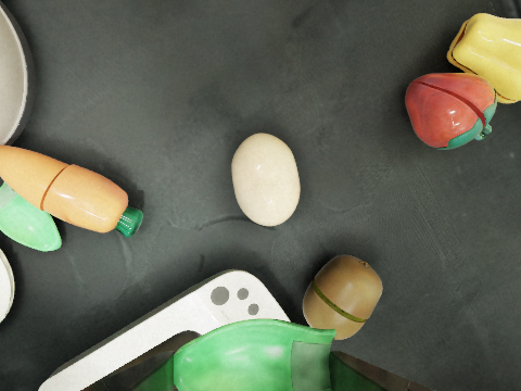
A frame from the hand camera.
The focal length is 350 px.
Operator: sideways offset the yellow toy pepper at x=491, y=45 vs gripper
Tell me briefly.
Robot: 14.5 cm to the right.
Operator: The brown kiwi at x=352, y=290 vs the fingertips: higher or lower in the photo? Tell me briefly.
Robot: The brown kiwi at x=352, y=290 is higher in the photo.
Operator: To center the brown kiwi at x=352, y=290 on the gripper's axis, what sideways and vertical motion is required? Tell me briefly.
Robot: Go 6.9 cm to the right and 2.0 cm down.
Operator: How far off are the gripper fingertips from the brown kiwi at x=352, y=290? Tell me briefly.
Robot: 12.8 cm from the fingertips.
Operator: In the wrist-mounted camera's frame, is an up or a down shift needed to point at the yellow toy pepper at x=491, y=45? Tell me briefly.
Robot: That's a move up.
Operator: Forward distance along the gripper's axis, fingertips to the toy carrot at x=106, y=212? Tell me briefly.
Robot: Looks like 10.0 cm.
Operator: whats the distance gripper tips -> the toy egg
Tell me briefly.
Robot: 11.8 cm in a straight line.
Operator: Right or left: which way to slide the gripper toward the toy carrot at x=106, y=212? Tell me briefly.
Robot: My answer: left.
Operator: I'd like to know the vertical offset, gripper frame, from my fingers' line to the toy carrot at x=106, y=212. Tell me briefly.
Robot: 3.5 cm up in the tool frame.
